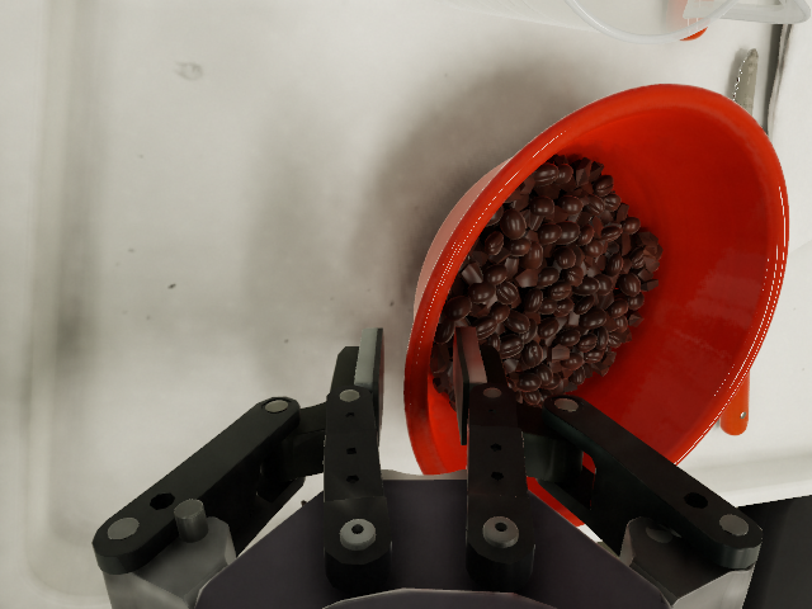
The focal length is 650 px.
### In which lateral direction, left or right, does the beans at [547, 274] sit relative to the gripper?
right

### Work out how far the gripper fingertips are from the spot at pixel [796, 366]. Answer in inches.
11.4

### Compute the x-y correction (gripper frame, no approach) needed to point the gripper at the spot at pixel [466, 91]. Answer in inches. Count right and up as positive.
[+0.6, +3.1]

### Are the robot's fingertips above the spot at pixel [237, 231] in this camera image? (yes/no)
no

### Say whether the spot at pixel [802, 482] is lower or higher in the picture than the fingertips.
lower

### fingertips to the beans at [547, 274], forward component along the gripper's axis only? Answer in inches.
1.2

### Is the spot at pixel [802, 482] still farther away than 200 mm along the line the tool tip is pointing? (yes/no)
no

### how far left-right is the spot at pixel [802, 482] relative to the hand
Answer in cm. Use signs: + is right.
+24.3

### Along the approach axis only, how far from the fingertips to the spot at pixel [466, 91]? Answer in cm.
4.1

